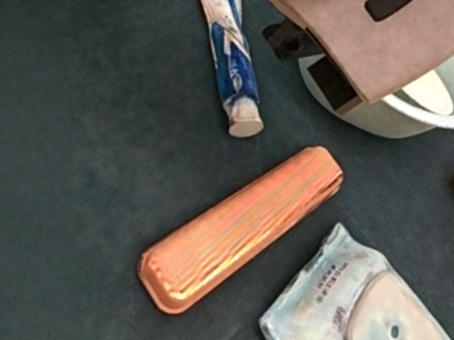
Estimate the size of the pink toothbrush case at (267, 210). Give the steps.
Physical size ≈ 19.3 cm
Opposite edges: (148, 291), (337, 164)
Size in pixels = sqrt((337 - 148)^2 + (291 - 164)^2) = 228 px
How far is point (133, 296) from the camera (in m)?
0.29
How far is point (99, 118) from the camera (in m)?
0.34
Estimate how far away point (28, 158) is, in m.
0.30
